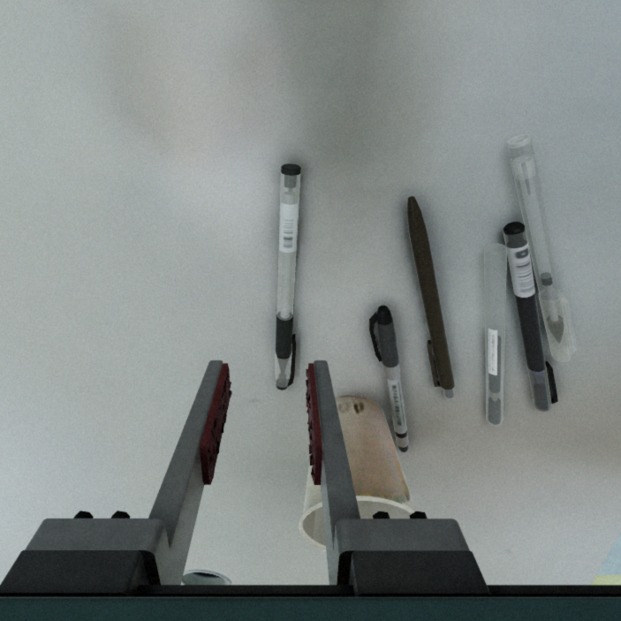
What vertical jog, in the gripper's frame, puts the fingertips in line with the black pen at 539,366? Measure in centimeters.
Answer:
Down 3.7 cm
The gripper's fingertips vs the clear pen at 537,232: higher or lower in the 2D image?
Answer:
Lower
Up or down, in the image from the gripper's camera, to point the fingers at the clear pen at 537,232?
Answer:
Up
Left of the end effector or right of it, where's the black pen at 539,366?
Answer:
Right
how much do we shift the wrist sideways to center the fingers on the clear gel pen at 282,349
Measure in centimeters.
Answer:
Right 0.4 cm
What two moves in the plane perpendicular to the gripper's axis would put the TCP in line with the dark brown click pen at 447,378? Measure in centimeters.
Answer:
Right 10.7 cm, then down 5.1 cm
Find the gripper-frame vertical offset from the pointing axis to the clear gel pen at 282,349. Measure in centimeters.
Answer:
Down 3.1 cm
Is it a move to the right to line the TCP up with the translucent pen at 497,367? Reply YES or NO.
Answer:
YES
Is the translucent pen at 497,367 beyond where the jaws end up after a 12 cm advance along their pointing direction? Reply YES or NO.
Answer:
NO
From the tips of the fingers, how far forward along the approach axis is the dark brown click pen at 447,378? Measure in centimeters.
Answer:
About 6.3 cm
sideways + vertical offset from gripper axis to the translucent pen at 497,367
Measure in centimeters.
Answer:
Right 13.4 cm, then down 3.9 cm
